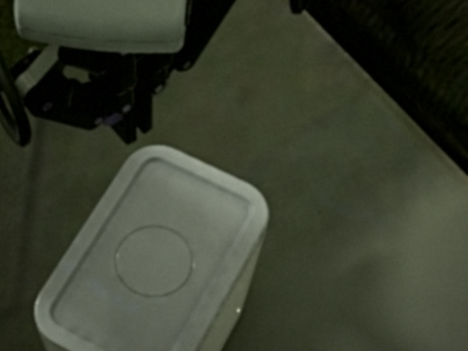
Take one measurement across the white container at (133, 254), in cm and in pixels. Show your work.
True size ≈ 10.5 cm
Endpoints: (83, 226), (223, 304)
Apparent size = √((223 − 83)² + (304 − 226)²) = 160 px
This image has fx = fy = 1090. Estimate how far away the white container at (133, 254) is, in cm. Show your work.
Depth = focal length × true size / apparent size = 1090 × 10.5 / 160 = 71.5 cm
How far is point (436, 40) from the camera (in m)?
1.046
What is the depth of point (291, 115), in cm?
95.6
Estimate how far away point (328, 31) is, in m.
1.153
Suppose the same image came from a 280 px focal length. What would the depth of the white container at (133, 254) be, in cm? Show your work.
Depth = focal length × true size / apparent size = 280 × 10.5 / 160 = 18.4 cm
